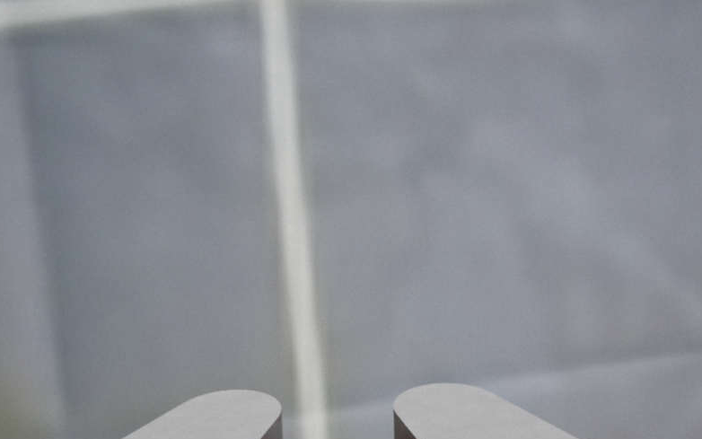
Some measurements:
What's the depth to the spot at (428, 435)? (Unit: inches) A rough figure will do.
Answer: 4 in
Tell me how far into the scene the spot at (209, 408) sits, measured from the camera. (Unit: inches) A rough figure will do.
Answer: 5 in
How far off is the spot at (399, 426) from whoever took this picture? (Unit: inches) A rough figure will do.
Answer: 5 in
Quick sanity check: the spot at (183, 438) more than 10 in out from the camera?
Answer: no
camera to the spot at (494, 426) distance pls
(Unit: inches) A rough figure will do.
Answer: 4 in
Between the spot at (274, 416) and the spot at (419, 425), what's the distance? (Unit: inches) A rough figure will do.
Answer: 1 in
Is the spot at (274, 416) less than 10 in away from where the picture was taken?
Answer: yes
